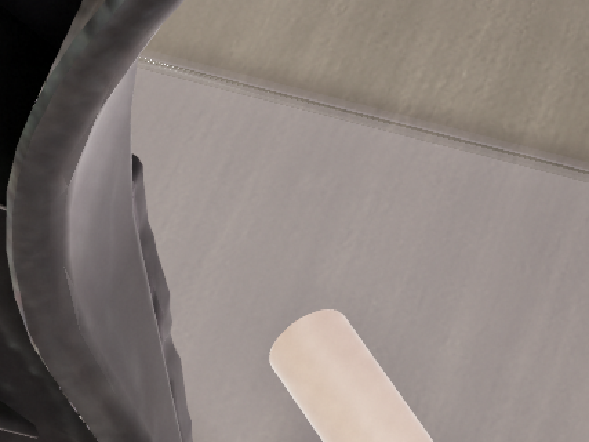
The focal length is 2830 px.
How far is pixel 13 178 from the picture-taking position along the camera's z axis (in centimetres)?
18.2

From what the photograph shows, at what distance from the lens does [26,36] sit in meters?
0.194

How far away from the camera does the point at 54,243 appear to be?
0.623ft

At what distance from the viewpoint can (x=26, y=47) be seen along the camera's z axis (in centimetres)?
19.4

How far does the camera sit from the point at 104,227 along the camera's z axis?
0.203 m

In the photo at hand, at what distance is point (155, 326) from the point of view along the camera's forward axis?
0.726 feet

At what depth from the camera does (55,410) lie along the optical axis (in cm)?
23.2

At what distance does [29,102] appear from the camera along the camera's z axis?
192mm

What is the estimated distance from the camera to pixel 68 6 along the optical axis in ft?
0.630
